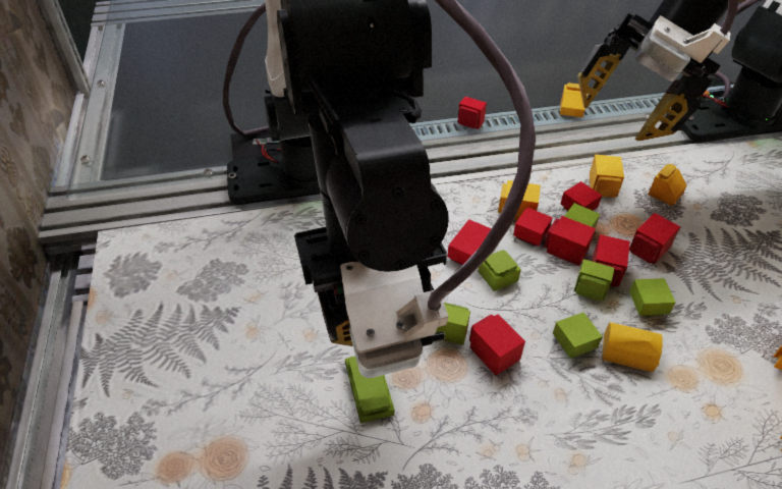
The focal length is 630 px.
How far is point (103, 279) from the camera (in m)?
0.671
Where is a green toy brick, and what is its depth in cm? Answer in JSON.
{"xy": [656, 305], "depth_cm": 62.2}
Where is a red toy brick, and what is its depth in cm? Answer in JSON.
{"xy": [487, 346], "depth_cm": 57.9}
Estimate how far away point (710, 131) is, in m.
0.836
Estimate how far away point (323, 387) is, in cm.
58.2
